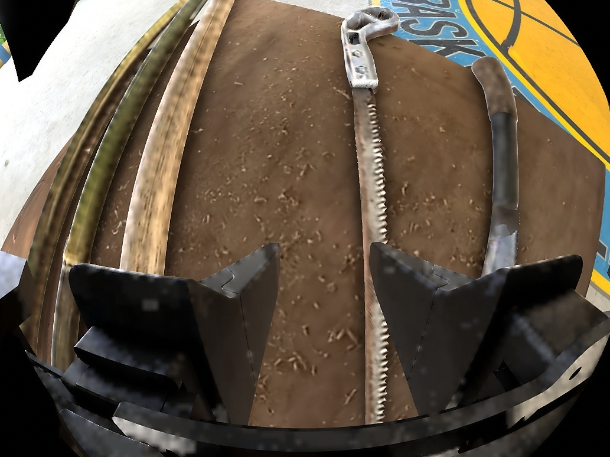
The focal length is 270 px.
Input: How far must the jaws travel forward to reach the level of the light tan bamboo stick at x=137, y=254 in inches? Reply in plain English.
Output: 1.5 inches or so.
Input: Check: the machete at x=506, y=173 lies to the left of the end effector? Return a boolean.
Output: false
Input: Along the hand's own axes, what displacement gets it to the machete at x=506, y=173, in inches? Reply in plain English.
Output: Using the gripper's own axes, the move from the fingertips to the machete at x=506, y=173 is 5.4 inches right, 1.0 inches up and 2.3 inches forward.
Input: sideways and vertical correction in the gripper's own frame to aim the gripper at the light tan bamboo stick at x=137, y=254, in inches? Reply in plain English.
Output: The gripper should go 4.6 inches left and 0.9 inches down.
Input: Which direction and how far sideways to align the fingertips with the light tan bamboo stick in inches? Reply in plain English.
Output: 4.6 inches left.
